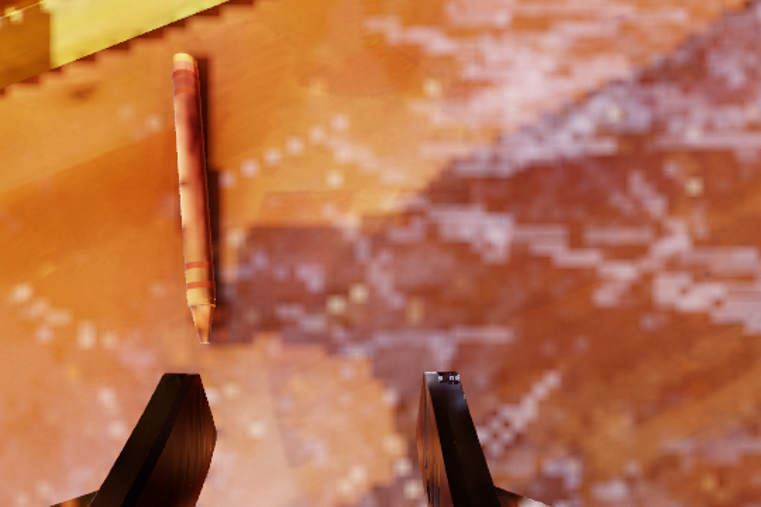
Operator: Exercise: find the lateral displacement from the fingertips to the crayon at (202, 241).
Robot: Left by 3.6 cm
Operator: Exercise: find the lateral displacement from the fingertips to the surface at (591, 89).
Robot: Right by 8.8 cm
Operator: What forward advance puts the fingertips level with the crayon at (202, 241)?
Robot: 4.7 cm
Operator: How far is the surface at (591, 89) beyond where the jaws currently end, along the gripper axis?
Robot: 8.8 cm
